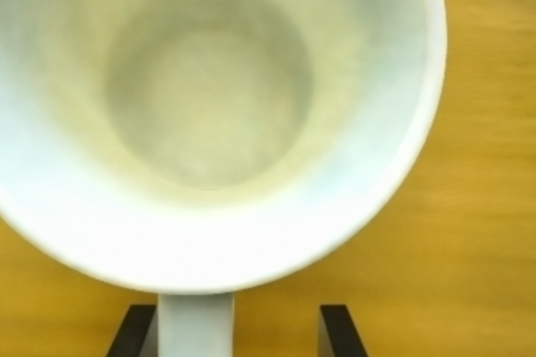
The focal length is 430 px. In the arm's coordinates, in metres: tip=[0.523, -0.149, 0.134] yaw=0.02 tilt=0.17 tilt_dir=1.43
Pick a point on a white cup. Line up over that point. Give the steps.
White cup: at (289, 92)
Where the gripper would land: (236, 277)
Error right in the picture ≈ 0.020 m
Error up in the picture ≈ 0.071 m
Picture right, in the arm's axes = (cos(yaw), sin(yaw)) = (cos(0.02), sin(0.02)) = (1.000, 0.020)
Picture up, in the arm's axes = (-sin(yaw), cos(yaw)) = (-0.020, 1.000)
Move = error right × picture right + error up × picture up = 0.020 × (1.000, 0.020) + 0.071 × (-0.020, 1.000) = (0.019, 0.071) m
New position = tip + move = (0.523, -0.149) + (0.019, 0.071) = (0.542, -0.078) m
Length of the move = √(0.019² + 0.071²) = 0.073 m
Lined up already (within 0.02 m)? 0.073 ≥ 0.02, so no
